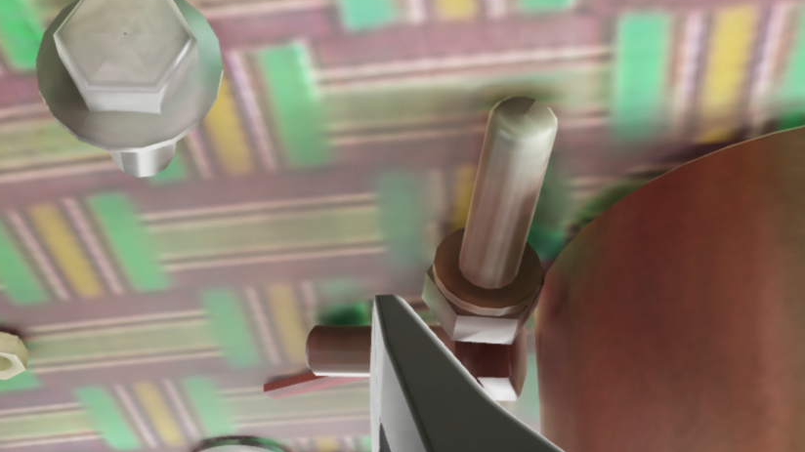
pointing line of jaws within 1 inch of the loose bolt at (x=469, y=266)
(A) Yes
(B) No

(B)

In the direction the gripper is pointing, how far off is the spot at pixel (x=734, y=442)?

0.3 inches.

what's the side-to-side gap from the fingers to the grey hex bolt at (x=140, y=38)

Left by 0.2 inches.

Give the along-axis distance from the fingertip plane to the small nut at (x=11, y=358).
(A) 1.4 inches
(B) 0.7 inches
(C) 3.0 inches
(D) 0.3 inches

(C)

